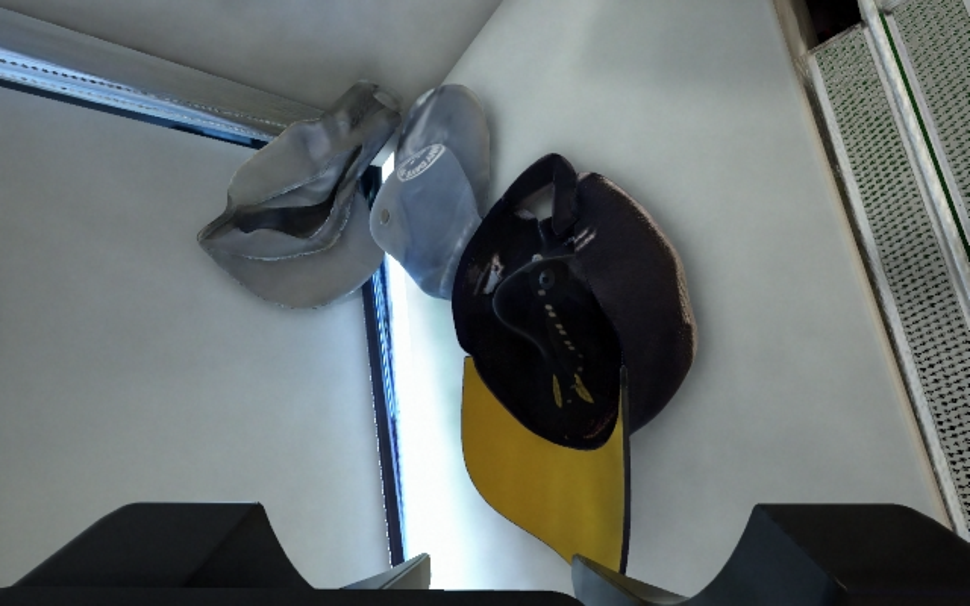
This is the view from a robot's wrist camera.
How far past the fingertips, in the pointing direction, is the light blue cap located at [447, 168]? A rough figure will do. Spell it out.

nine inches

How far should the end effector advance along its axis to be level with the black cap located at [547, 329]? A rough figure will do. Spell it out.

five inches

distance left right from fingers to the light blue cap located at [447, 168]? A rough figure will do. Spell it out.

left: two inches

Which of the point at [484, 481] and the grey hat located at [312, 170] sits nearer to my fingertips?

the point at [484, 481]

